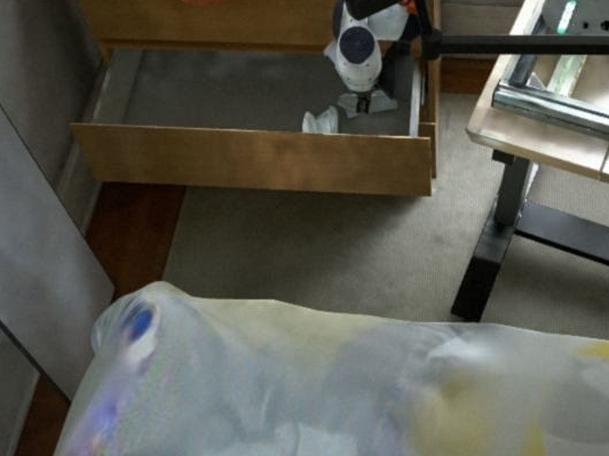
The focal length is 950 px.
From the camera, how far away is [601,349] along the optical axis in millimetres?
1507

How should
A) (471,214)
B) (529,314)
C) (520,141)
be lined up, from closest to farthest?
(520,141)
(529,314)
(471,214)

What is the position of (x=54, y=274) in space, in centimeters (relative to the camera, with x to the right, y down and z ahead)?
(-55.4, 10.4, 211.6)

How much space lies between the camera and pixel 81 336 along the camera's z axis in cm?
225.6

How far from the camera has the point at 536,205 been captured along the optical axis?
2320 mm

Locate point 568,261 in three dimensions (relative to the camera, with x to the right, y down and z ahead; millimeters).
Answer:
(660, 83, 2353)

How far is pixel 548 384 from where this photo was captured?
144.3cm

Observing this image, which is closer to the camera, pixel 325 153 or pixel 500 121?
pixel 500 121

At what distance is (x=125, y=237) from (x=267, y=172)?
55.8 cm

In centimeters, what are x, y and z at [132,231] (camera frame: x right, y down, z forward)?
(-45.9, 0.9, 253.7)

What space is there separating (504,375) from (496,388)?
0.026m

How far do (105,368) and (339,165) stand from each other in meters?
0.787

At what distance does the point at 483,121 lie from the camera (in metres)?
1.687

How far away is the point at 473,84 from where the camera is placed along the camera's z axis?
8.961 ft

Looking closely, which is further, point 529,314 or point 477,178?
point 477,178

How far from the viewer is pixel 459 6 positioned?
263.4 cm

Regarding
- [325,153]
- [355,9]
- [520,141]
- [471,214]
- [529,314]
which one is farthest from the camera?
[471,214]

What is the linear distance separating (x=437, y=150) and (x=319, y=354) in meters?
1.221

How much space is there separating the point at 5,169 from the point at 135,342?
0.594 meters

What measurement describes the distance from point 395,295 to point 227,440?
3.240 ft

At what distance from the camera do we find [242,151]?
2.106 metres

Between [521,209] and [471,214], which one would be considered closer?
[521,209]

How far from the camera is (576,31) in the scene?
171.1cm
